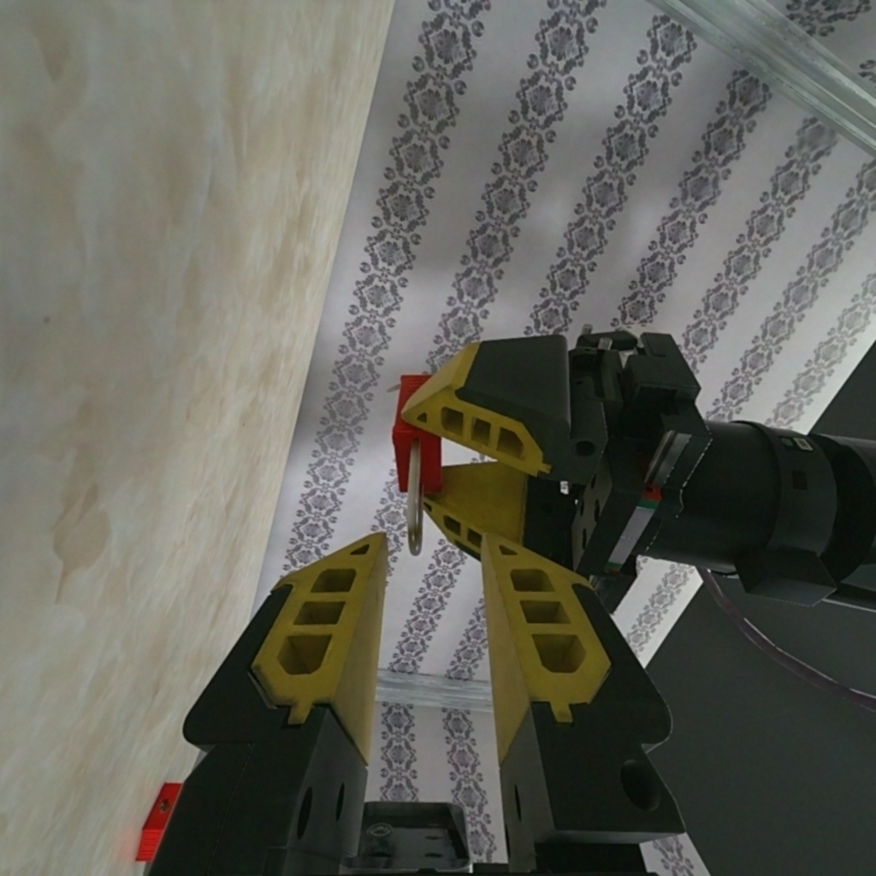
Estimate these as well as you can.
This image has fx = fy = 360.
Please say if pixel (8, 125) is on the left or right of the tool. left
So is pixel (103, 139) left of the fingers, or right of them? left
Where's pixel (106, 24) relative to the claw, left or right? left
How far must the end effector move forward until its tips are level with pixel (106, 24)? 5.7 centimeters
